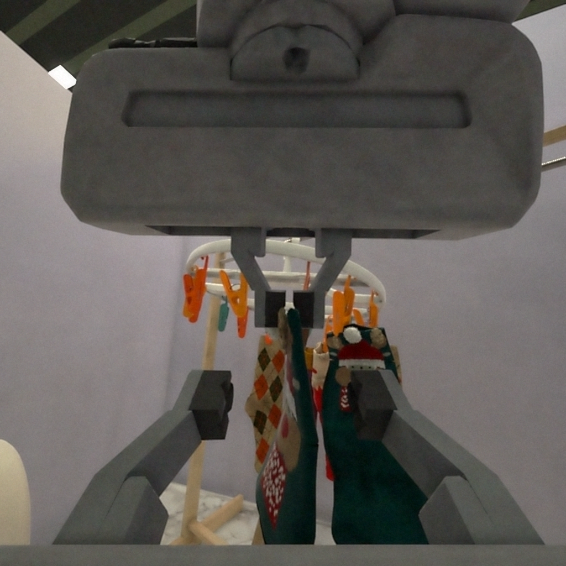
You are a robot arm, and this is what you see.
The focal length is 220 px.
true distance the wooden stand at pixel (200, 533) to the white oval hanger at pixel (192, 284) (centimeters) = 43.9
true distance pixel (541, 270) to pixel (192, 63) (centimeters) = 70.6
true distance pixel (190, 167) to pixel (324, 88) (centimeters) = 6.4
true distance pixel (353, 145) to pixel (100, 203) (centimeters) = 10.8
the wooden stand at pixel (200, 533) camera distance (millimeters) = 380
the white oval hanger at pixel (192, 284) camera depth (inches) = 12.2
